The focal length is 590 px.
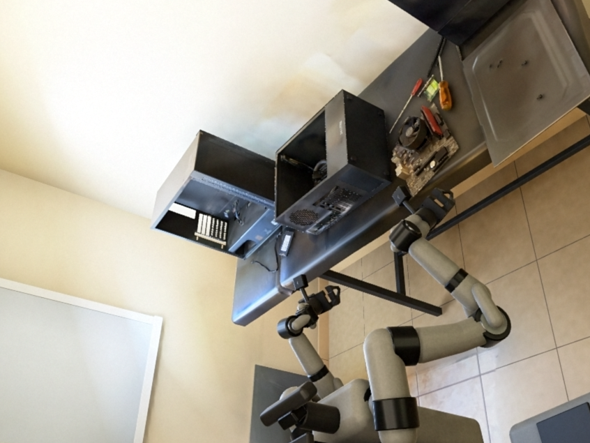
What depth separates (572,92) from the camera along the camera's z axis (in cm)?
139.9

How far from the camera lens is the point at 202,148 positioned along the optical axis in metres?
2.271

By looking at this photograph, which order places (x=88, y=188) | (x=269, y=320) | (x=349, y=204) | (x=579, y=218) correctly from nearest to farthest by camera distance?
(x=349, y=204)
(x=579, y=218)
(x=88, y=188)
(x=269, y=320)

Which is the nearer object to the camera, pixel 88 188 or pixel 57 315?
pixel 57 315

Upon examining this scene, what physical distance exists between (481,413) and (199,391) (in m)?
1.316

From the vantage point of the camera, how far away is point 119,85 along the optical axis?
2363 mm

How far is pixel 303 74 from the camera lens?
228.6 centimetres

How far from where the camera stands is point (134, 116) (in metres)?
2.511

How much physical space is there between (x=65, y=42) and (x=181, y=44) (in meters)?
0.427

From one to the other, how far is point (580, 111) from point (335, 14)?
1119 millimetres

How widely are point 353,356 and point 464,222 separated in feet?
3.189

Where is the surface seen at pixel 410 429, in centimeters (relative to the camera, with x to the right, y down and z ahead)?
(23.9, 42.9, 123.2)

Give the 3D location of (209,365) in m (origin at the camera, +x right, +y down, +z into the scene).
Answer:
(-0.426, 0.717, 2.998)

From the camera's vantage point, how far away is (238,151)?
7.778ft

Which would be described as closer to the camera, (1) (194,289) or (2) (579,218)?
(2) (579,218)

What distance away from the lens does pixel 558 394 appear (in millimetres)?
2134

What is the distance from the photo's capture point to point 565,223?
2.331 meters
